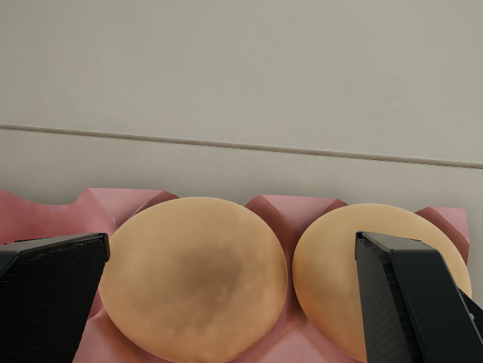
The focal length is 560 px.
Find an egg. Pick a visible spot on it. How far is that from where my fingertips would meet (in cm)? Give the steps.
Where the fingertips would meet: at (232, 243), depth ≈ 10.9 cm
Egg: at (196, 304), depth ≈ 12.1 cm
Ahead = object depth - fingertip depth = 12.1 - 10.9 = 1.2 cm
Right of the fingertips ≈ -0.9 cm
Down from the fingertips ≈ 1.5 cm
Total distance = sqrt(ahead^2 + right^2 + down^2) = sqrt(1.2^2 + (-0.9)^2 + 1.5^2) = 2.1 cm
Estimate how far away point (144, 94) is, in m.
0.224
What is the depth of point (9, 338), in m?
0.072
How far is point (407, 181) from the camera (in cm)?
20.1
